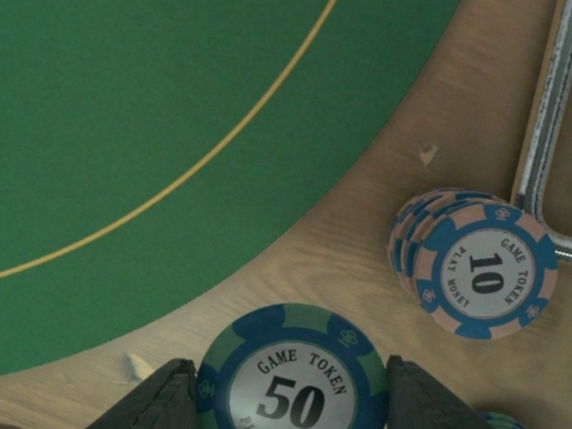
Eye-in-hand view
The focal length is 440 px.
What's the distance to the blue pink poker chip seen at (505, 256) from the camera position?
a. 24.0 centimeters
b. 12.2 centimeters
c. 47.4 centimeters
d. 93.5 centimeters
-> b
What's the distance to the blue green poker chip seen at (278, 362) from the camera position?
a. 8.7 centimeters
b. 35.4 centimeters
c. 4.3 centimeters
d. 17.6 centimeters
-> a
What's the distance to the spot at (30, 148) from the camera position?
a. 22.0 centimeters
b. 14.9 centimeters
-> b
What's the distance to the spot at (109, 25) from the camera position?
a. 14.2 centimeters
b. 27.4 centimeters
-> a
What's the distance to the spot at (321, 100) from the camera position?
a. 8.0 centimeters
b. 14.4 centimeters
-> b
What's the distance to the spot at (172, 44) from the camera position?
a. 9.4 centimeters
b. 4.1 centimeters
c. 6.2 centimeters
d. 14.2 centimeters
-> d
